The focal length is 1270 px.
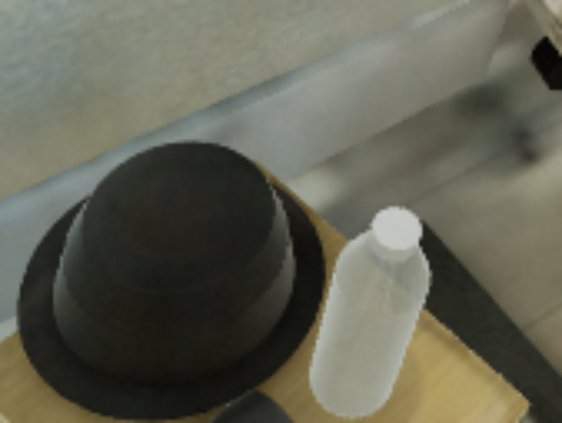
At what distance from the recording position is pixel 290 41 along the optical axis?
1.132 metres

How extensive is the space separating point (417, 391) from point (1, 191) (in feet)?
1.217

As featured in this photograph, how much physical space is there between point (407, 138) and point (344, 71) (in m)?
0.240

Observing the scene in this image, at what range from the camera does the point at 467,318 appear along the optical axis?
1334mm

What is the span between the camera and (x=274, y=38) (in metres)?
1.114

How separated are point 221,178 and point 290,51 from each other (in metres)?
0.279

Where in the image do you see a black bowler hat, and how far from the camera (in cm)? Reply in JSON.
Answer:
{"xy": [174, 338], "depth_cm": 87.3}

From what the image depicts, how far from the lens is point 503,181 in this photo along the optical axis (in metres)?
1.443

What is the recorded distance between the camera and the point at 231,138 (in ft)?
3.996

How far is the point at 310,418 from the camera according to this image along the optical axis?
90.9 centimetres

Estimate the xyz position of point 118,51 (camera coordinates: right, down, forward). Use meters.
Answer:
(-0.124, -0.123, 1.004)

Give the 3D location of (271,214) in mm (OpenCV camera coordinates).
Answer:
(-6, 2, 889)

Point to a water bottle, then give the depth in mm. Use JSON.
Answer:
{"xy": [370, 324], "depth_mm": 796}

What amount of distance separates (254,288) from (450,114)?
0.663 m

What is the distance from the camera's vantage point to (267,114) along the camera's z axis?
122.4cm

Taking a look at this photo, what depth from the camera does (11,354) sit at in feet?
3.019
